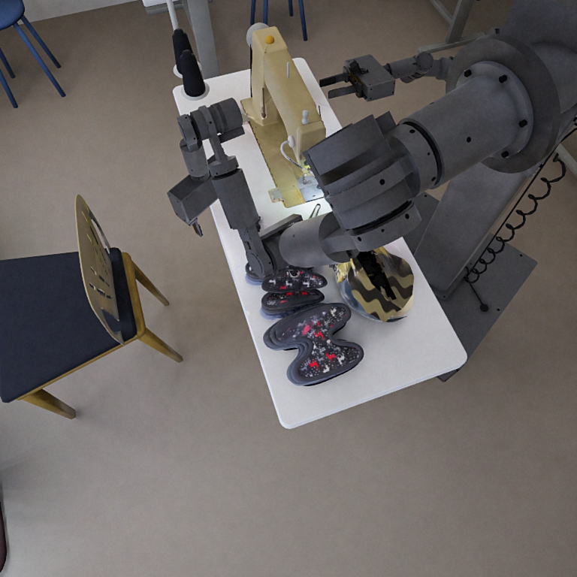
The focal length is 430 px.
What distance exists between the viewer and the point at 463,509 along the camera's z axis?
5.063 feet

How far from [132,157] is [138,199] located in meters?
0.29

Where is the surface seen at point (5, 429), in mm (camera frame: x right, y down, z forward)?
(-1100, 548, 1681)

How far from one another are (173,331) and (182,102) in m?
0.92

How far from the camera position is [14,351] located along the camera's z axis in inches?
53.17

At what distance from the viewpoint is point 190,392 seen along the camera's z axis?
1739 millimetres

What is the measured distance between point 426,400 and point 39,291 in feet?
4.83

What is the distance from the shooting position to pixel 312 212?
123.7 centimetres

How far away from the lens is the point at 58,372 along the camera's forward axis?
1323mm

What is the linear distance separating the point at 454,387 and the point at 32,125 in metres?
2.56

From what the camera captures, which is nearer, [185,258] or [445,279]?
[445,279]

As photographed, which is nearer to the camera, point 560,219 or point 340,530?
point 340,530

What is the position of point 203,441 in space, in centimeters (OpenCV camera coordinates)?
(-32.7, 58.5, 165.5)

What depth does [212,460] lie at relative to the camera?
162.5 centimetres

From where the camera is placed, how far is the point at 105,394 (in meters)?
1.74

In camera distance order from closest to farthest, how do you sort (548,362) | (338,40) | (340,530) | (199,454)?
1. (340,530)
2. (199,454)
3. (548,362)
4. (338,40)

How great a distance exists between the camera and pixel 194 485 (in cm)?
158.6
